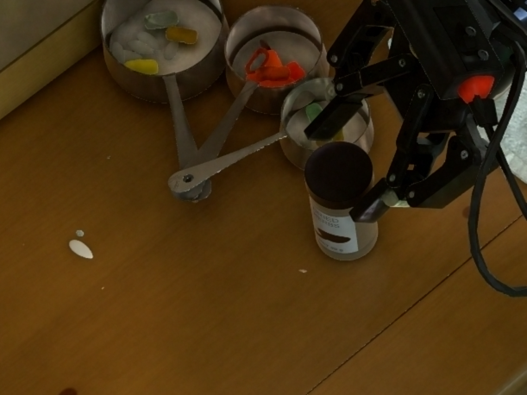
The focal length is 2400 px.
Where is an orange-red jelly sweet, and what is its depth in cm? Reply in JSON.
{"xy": [279, 77], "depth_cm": 164.6}
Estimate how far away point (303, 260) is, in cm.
160.3
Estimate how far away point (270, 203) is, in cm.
162.5
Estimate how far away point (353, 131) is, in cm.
164.1
